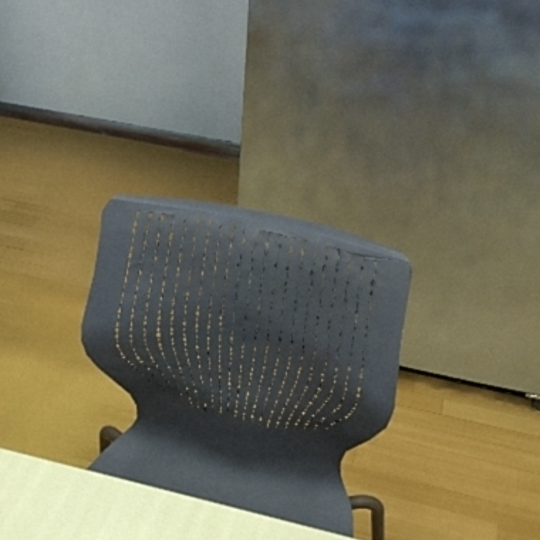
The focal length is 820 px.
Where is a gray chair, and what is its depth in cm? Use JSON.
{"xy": [299, 469], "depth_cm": 129.7}
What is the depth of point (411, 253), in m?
1.80
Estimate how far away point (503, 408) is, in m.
2.00
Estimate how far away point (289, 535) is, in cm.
87.8
